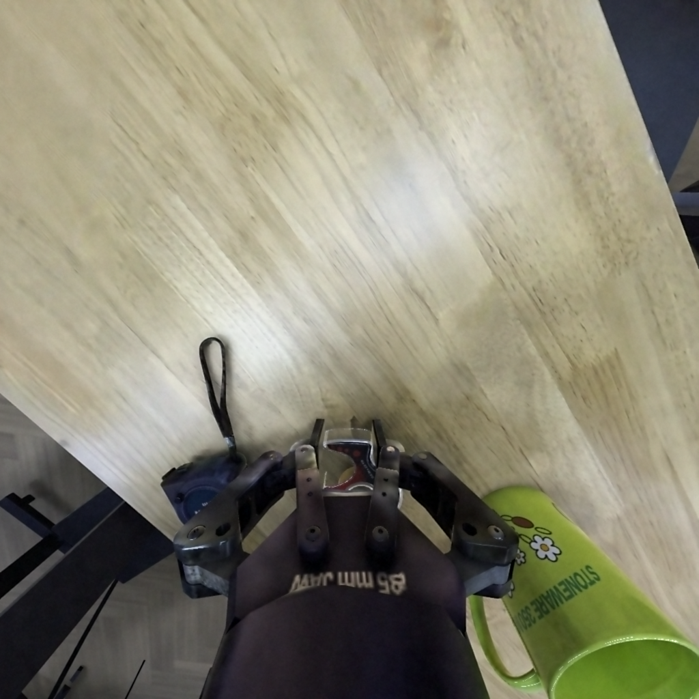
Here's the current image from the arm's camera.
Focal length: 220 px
Measure the black tape measure at column 208, row 477 to the surface at column 588, row 491, straight line.
a. 15.5 centimetres b. 10.5 centimetres c. 33.7 centimetres d. 22.9 centimetres
=> c
Compute the depth of the black tape measure at column 208, row 477 in camera coordinates.
a. 9.4 centimetres b. 31.7 centimetres c. 17.2 centimetres d. 58.3 centimetres
=> c
What's the distance to the surface at column 554, row 131 from the camera position?
a. 30.7 centimetres b. 6.7 centimetres c. 3.1 centimetres d. 14.4 centimetres
=> d
The surface at column 207, row 317 is how far from the camera?
a. 17.5 centimetres b. 10.8 centimetres c. 6.6 centimetres
=> a
distance from camera to the surface at column 588, row 491?
a. 4.5 centimetres b. 20.7 centimetres c. 44.6 centimetres d. 9.6 centimetres
=> b
What's the distance from my viewpoint to the surface at column 218, row 244?
a. 16.3 centimetres b. 26.8 centimetres
=> a
